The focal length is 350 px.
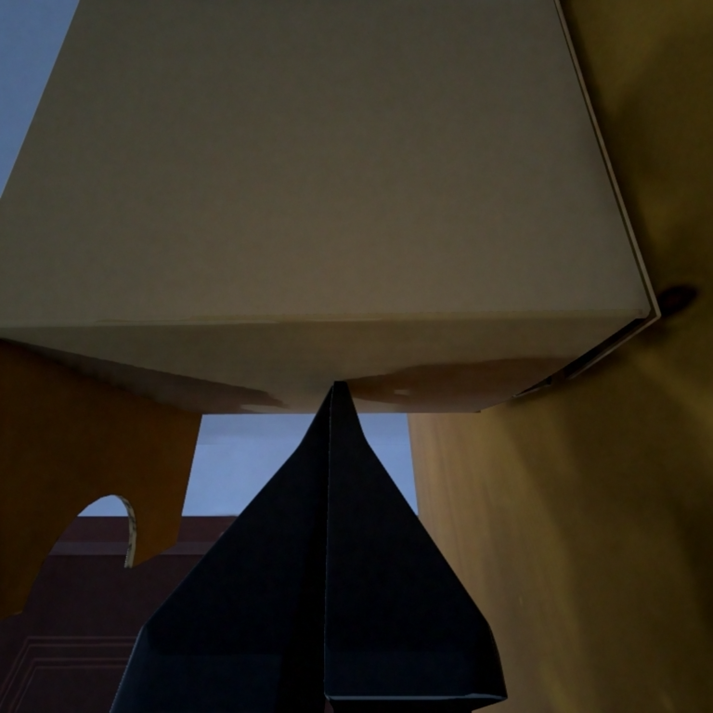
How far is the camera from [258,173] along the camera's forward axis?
8.1cm

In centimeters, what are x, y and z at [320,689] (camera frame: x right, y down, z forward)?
(-0.8, 7.0, 7.4)

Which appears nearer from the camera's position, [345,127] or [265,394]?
[345,127]

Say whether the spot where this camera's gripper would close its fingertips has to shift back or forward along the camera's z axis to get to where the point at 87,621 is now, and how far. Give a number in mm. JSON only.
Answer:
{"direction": "forward", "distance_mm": 1095}

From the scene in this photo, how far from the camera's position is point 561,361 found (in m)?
0.090

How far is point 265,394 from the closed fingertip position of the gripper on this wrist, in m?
0.025

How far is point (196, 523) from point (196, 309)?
1443 millimetres

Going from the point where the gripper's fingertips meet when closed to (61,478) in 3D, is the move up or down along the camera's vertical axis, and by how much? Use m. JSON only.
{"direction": "down", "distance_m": 0.020}

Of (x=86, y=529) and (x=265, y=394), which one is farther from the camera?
(x=86, y=529)

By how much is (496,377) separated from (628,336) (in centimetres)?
3.3

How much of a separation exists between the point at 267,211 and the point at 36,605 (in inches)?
72.60

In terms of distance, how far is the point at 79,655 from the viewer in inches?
45.17

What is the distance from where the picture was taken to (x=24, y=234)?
7.5 cm

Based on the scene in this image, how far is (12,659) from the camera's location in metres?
1.139

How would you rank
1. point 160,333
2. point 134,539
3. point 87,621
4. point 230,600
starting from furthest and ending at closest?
point 87,621
point 134,539
point 160,333
point 230,600

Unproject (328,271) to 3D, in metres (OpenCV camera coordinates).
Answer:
(-0.006, -0.017, 0.072)

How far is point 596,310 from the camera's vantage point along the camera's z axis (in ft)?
0.225

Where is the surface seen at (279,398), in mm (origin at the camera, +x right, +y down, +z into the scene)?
(-27, 15, 126)

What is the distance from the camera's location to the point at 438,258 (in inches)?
2.86

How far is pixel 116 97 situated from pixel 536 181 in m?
0.105

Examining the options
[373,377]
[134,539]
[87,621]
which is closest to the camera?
[373,377]

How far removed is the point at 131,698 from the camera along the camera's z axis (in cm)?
3.8

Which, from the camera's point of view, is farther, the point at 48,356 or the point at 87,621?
the point at 87,621

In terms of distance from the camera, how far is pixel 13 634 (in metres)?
1.182

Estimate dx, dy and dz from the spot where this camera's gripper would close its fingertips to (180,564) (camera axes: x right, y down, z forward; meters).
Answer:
(-0.660, 0.776, 1.215)

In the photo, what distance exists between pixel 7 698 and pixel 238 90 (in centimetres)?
181.9

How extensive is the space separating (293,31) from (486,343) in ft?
0.329
